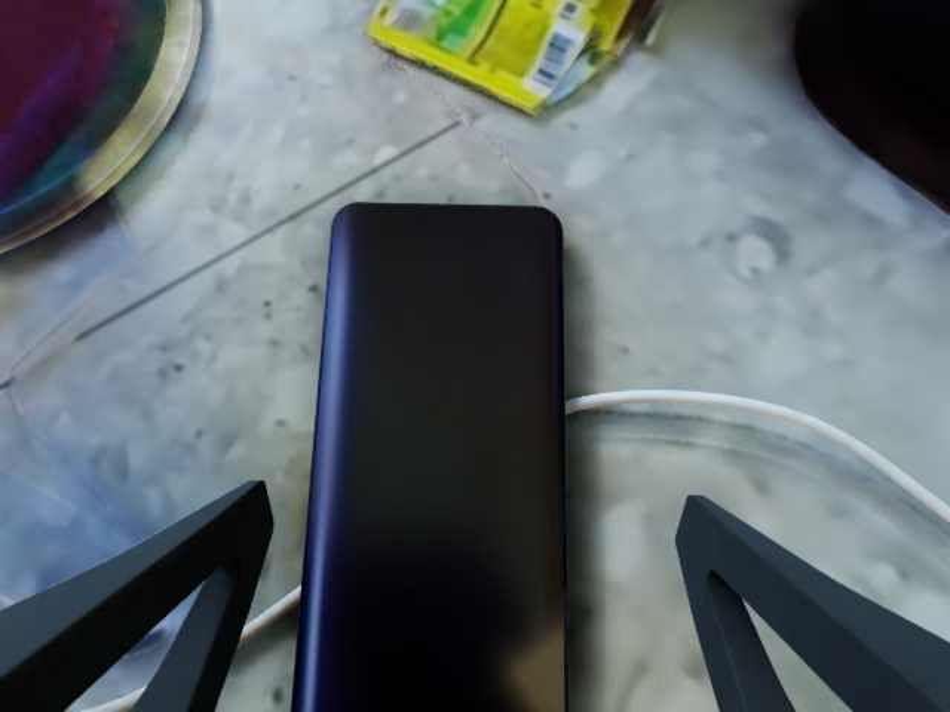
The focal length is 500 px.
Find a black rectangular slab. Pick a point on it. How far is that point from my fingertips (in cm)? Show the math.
Where the fingertips would meet: at (475, 508), depth ≈ 10.8 cm
Black rectangular slab: at (416, 432), depth ≈ 12.6 cm
Forward = object depth - fingertip depth = 12.6 - 10.8 = 1.8 cm
Right of the fingertips ≈ -1.5 cm
Down from the fingertips ≈ -1.4 cm
Straight-line distance = sqrt(forward^2 + right^2 + down^2) = sqrt(1.8^2 + (-1.5)^2 + (-1.4)^2) = 2.7 cm
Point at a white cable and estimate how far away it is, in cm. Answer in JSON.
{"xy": [584, 404], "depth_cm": 13.2}
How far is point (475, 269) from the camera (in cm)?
13.5
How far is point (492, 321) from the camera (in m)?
0.132
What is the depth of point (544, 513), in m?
0.122
